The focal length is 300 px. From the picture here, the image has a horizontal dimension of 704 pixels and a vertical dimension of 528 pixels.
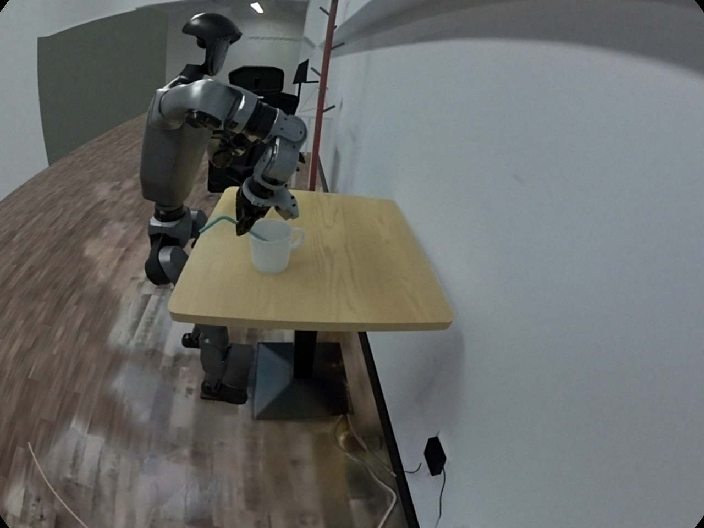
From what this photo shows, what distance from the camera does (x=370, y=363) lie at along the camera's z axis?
4.159 ft

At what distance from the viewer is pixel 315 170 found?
1798 millimetres

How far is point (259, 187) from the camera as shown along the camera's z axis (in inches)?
18.20

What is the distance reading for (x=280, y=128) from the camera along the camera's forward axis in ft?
1.358

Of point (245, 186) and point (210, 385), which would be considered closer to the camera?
point (245, 186)

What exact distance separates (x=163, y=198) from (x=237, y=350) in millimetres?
835

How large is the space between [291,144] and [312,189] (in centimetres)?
147.3

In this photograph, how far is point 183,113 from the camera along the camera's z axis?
372 mm

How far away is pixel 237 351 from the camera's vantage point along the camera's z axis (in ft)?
4.091

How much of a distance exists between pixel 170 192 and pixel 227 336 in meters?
0.472

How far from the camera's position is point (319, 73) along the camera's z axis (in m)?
1.456

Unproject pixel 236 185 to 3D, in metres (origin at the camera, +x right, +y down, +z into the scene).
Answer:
(-0.809, -0.548, 1.930)

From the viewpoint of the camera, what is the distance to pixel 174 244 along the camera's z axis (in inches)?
28.62

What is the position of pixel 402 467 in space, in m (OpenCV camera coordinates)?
(0.177, 0.713, 0.869)

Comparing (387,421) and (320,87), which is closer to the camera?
(387,421)

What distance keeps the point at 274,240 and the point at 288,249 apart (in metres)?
0.071

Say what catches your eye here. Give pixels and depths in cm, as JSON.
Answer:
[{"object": "white cup", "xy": [279, 253], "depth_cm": 60.8}, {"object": "black power adapter", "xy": [435, 458], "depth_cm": 58.9}, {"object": "red coat stand", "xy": [317, 139], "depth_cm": 167.5}]

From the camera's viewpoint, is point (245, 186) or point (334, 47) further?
point (334, 47)
